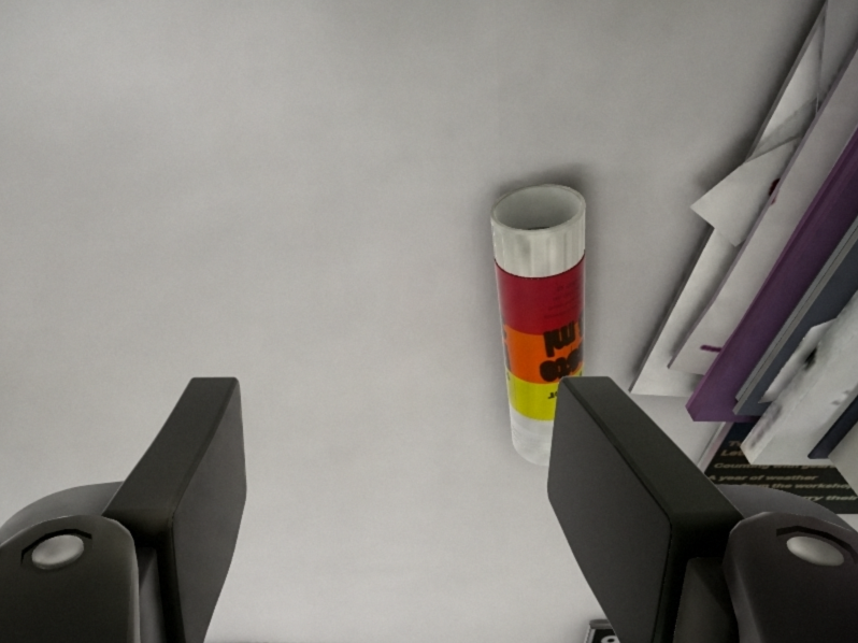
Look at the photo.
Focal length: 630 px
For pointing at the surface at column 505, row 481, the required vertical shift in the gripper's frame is down.
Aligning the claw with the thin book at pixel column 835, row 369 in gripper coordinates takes 15.3cm right and 3.3cm down.
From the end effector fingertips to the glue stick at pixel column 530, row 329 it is 12.7cm.
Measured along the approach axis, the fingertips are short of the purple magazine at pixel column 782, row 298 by 11.2cm.
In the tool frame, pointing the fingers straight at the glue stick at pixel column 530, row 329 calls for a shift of 5.2cm right and 2.1cm down.
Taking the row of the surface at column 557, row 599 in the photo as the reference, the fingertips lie above it.
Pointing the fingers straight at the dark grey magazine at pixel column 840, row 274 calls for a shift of 14.3cm right and 0.1cm up.
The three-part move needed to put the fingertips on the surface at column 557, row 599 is 11.7cm right, 23.7cm down and 22.7cm forward.
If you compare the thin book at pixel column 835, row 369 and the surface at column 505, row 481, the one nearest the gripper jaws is the thin book at pixel column 835, row 369.
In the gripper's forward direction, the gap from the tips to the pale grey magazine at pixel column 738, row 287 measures 11.9cm.
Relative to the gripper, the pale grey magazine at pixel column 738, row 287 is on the right.
